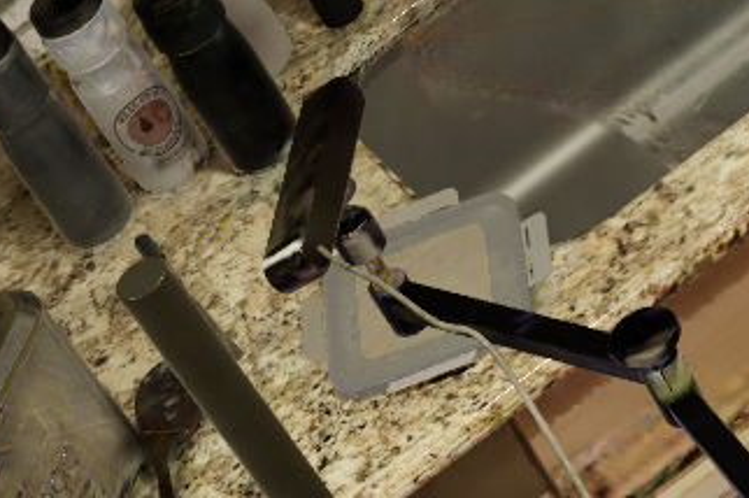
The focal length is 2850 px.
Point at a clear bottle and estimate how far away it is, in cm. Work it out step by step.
Position in the image: (112, 66)
Edge pixels: (95, 121), (162, 76)
Apparent size = √((162 − 95)² + (121 − 76)²) = 81 px
Actual size ≈ 7.2 cm
Distance from the camera = focal length × actual size / apparent size = 2850 × 7.2 / 81 = 253.3 cm
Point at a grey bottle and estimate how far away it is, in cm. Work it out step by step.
Position in the image: (12, 98)
Edge pixels: (16, 171), (81, 126)
Apparent size = √((81 − 16)² + (171 − 126)²) = 79 px
Actual size ≈ 7.0 cm
Distance from the camera = focal length × actual size / apparent size = 2850 × 7.0 / 79 = 252.5 cm
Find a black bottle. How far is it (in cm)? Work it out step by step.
Position in the image: (222, 98)
Edge pixels: (191, 106), (260, 60)
Apparent size = √((260 − 191)² + (106 − 60)²) = 83 px
Actual size ≈ 7.3 cm
Distance from the camera = focal length × actual size / apparent size = 2850 × 7.3 / 83 = 250.7 cm
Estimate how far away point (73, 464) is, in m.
2.228
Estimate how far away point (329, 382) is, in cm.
228.7
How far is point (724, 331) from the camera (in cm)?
227.0
